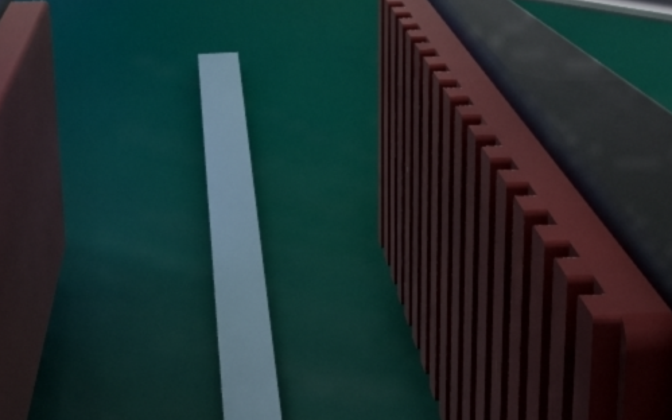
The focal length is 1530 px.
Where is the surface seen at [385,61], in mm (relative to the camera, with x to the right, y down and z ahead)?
(4, -11, 119)

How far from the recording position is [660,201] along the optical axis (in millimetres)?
68

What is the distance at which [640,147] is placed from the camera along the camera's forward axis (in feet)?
0.249

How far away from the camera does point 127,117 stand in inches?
6.24

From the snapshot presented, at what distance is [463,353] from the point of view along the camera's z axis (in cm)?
8.8

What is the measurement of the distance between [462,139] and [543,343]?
0.021m

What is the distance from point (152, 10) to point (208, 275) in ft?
0.181

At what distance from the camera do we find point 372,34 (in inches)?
6.88

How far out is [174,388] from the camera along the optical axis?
0.122 meters

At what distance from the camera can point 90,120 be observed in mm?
158

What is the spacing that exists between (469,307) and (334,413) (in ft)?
0.119

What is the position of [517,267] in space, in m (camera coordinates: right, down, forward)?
(0.008, 0.003, 0.072)

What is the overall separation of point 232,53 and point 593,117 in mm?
90

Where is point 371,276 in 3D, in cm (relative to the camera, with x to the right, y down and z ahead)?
(0.3, 0.6, 13.5)

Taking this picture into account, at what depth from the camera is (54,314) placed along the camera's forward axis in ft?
0.425

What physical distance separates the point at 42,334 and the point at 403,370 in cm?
3.1

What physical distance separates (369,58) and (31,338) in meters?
0.078

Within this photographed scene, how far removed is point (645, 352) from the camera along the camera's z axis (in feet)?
0.190
